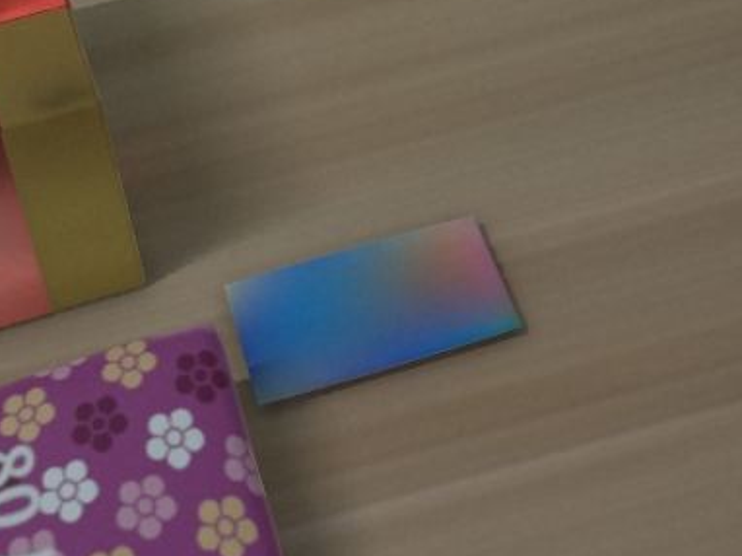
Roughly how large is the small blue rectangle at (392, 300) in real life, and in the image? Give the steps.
Real size ≈ 12.9 cm
Edges: (241, 345), (496, 271)
Size in the image = √((496 - 241)² + (345 - 271)²) = 266 px
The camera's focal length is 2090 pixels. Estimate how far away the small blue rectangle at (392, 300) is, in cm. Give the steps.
Depth = focal length × real size / size in the image = 2090 × 12.9 / 266 = 101.4 cm
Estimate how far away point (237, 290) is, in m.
1.032
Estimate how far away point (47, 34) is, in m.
1.019
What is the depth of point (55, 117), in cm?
97.2
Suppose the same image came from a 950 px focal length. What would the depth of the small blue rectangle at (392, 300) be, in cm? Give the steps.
Depth = focal length × real size / size in the image = 950 × 12.9 / 266 = 46.1 cm
